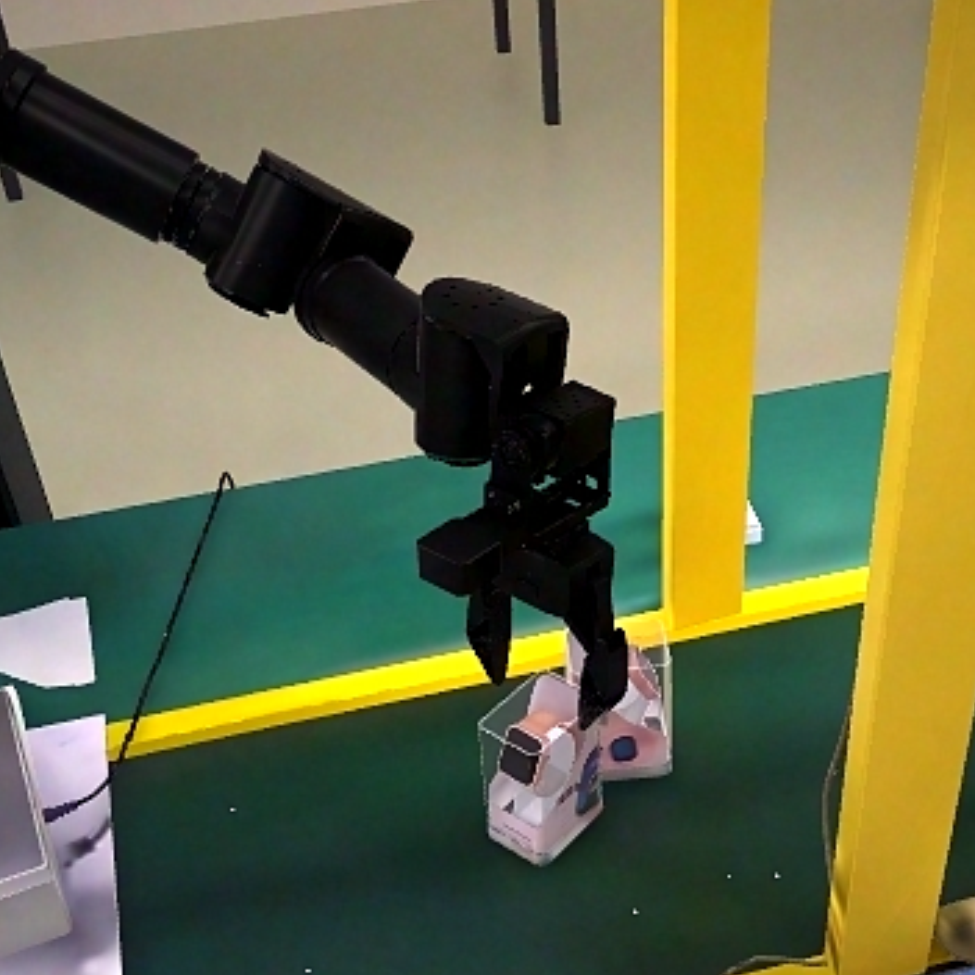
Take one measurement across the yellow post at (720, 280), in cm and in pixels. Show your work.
Actual span ≈ 8.0 cm
Edge pixels: (664, 280), (758, 280)
Span in the image = 758 - 664 = 94 px
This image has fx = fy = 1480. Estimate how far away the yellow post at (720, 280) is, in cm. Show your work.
Depth = focal length * actual span / span in the image = 1480 * 8.0 / 94 = 126.0 cm
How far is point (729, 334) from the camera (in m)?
1.26
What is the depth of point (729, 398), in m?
1.30
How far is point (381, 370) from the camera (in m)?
1.14
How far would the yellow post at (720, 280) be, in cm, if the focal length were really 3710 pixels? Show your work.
Depth = focal length * actual span / span in the image = 3710 * 8.0 / 94 = 315.7 cm
